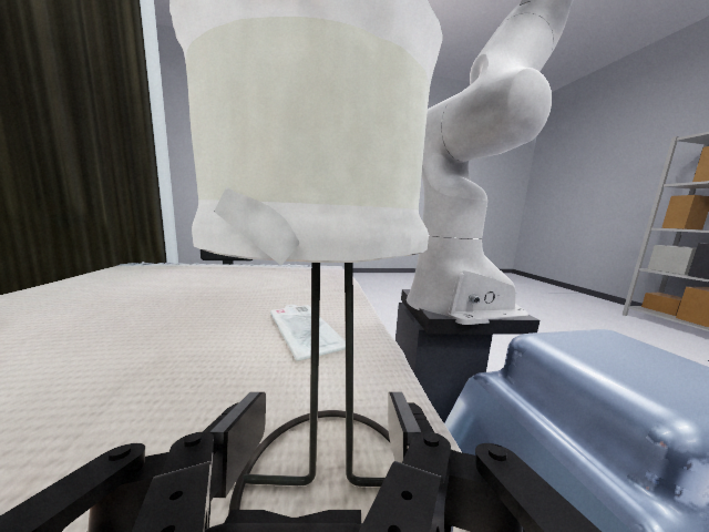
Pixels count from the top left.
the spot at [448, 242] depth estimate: 17in
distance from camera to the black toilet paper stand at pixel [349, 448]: 7in
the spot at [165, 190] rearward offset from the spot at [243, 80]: 36in
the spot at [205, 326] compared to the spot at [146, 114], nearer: The spot at [205, 326]
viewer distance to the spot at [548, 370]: 12in
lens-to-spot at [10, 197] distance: 33in
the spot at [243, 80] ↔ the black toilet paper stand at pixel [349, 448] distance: 8in
